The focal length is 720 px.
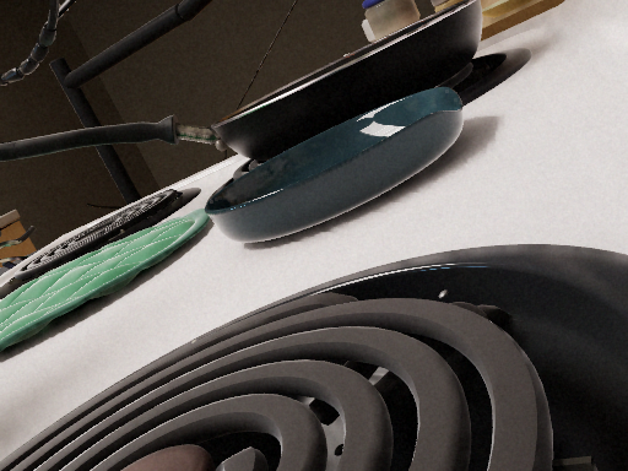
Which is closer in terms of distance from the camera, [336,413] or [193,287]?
[336,413]

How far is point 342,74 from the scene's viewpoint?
0.409m

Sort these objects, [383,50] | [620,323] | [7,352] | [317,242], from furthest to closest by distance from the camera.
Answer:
[383,50] → [7,352] → [317,242] → [620,323]

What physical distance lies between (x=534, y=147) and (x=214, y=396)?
0.155 m

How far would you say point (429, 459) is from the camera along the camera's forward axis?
94 mm

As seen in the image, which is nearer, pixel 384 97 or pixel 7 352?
pixel 7 352

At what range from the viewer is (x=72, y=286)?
379mm

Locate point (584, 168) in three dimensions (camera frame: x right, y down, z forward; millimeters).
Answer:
(78, -19, 207)

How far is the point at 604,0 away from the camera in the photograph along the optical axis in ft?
1.560

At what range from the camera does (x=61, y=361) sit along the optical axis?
282mm

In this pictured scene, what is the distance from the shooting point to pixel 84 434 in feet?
0.536

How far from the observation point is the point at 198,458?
12.8cm

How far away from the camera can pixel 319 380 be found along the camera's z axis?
0.133 meters

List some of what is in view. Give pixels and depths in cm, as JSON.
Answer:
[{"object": "black frying pan", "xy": [422, 55], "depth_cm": 41.9}, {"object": "coil stove burner", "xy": [218, 368], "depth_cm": 16.4}, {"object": "green pot holder", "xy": [77, 275], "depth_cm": 42.3}]

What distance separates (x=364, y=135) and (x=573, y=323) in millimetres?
254

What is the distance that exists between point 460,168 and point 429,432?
0.186 meters

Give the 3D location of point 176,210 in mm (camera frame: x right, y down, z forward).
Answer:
(-108, -20, 567)

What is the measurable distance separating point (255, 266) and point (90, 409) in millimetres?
109
